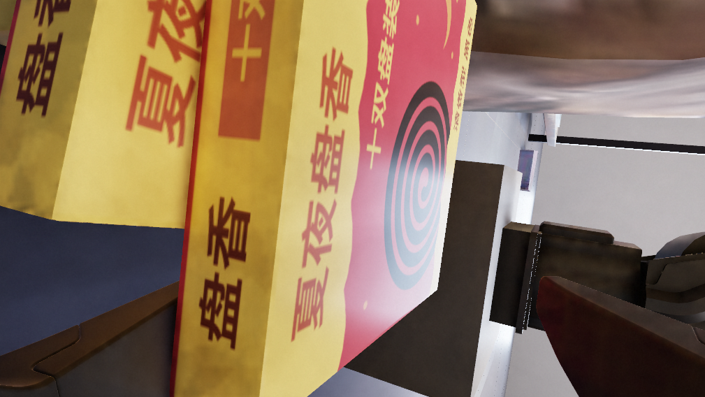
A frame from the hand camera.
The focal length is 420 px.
Give me the range from the camera to the point at (684, 10). Answer in inches. about 9.4 in
I want to know how far the point at (14, 217) is from the camera. Answer in inches. about 4.6 in
What's the as-the-crow-flies distance from the point at (601, 52) to the point at (14, 217) (inches)? about 11.4 in
I need to know if the point at (308, 149) is closer than 4 in to the camera. True or false? true
How far into the scene is the point at (601, 52), counting from the camera (inches)? about 9.8 in
Estimate how far from the lens the point at (69, 309) is. Answer in inches. about 5.3 in
From where this photo was taken, how far away is the point at (561, 296) (inches)? about 3.9 in
